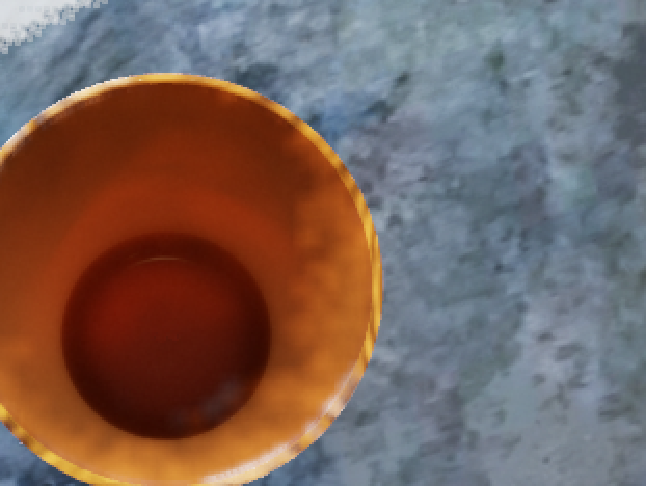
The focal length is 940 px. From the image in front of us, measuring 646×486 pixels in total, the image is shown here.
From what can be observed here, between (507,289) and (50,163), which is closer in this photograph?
(50,163)

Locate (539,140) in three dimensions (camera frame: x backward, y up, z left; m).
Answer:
(-0.274, 0.028, -0.059)

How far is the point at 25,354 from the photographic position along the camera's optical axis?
19.3 centimetres

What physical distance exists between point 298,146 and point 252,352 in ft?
0.270

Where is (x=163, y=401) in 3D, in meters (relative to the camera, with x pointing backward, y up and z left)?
(-0.238, -0.041, 0.041)

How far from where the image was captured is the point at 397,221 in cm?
26.2

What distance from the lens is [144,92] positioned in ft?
0.567

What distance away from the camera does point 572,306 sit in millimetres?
265

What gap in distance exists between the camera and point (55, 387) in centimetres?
20.7

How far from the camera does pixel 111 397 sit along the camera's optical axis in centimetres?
23.6

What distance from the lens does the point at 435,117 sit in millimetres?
271

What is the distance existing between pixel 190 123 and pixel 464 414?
0.115 metres

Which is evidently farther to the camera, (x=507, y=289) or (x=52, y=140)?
(x=507, y=289)

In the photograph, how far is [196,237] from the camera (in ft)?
0.800

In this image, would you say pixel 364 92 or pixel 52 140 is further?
pixel 364 92

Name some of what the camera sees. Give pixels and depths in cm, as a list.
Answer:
- orange cup [150, 356]: 24.0 cm

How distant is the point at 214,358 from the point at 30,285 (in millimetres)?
59

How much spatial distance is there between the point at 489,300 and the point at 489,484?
49 mm
